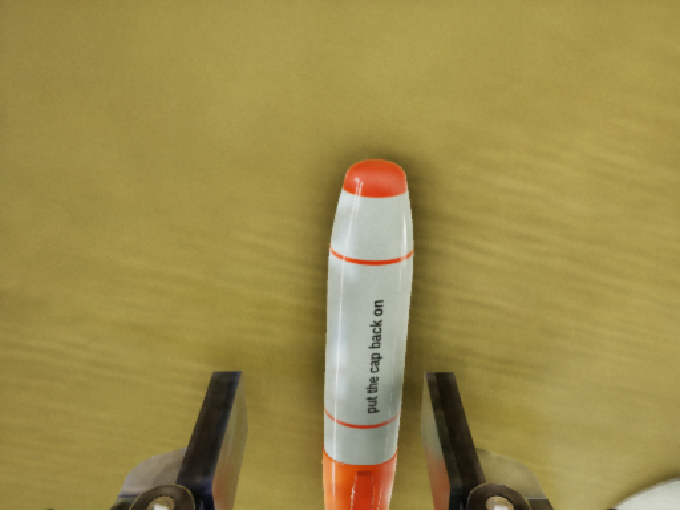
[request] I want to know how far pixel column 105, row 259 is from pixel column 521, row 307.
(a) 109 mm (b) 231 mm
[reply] a
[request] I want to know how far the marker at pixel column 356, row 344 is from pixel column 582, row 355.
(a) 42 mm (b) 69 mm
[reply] b
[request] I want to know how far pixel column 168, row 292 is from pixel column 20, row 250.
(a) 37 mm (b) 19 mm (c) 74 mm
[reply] a
